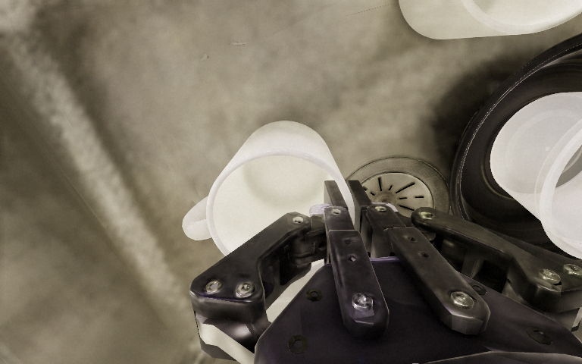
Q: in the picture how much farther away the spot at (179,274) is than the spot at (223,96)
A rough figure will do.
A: 3 inches
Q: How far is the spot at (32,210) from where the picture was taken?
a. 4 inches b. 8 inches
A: b
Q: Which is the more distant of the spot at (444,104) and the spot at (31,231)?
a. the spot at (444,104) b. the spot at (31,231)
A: a
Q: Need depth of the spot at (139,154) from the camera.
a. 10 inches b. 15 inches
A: a
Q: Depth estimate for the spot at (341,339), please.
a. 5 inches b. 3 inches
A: b
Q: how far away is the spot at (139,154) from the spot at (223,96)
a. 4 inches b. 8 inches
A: a
